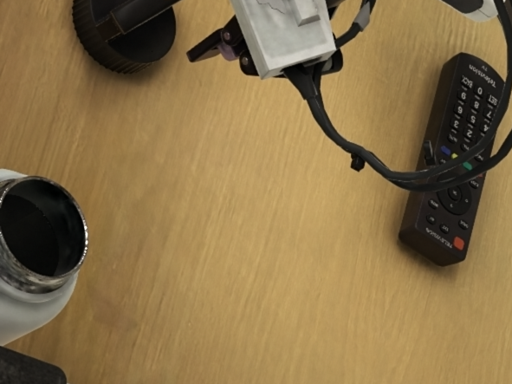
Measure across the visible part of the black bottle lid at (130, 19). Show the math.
Real size ≈ 7.0 cm
Opposite edges: (72, 17), (175, 21)
Apparent size = sqrt((175 - 72)^2 + (21 - 17)^2) = 103 px
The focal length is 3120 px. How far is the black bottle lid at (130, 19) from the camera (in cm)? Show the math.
Depth = focal length * real size / apparent size = 3120 * 7.0 / 103 = 212.0 cm
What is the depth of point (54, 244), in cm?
169.4
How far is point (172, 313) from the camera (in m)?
1.97
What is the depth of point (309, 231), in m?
2.07
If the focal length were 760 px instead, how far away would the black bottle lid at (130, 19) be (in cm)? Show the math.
Depth = focal length * real size / apparent size = 760 * 7.0 / 103 = 51.7 cm
